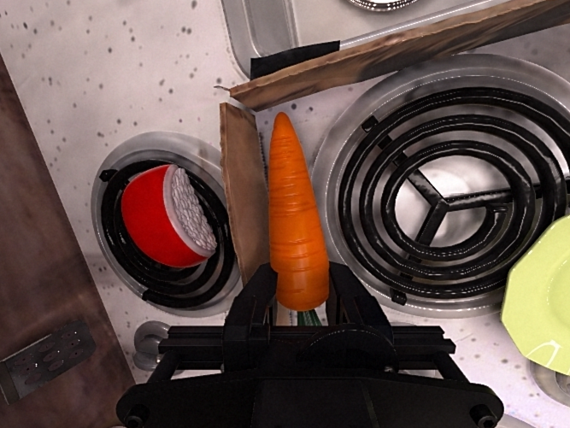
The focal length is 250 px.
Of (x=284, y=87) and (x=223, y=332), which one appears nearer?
(x=223, y=332)

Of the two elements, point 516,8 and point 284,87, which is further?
point 284,87

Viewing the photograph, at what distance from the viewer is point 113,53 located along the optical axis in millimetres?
151

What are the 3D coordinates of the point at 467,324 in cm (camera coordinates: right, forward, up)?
(10.2, 14.0, -6.1)

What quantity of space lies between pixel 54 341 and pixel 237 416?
0.17 metres

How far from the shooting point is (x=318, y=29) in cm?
17.4

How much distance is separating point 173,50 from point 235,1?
0.145ft

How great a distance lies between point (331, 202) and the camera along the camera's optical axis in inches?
5.30

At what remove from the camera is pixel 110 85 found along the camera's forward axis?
15.8cm

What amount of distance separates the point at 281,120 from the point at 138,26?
107 mm

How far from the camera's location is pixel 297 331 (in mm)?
92

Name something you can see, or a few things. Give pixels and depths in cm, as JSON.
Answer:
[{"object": "dark grey slotted spatula", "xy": [79, 334], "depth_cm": 18.0}, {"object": "orange carrot", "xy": [306, 245], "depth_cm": 11.1}]

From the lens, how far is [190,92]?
0.14 meters

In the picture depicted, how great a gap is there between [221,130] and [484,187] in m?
0.12

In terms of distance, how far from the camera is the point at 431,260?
0.12m

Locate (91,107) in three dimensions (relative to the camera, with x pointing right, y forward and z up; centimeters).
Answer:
(-12.4, 16.6, 6.9)

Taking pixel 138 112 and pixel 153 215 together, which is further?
pixel 138 112

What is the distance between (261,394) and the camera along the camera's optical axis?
0.205ft
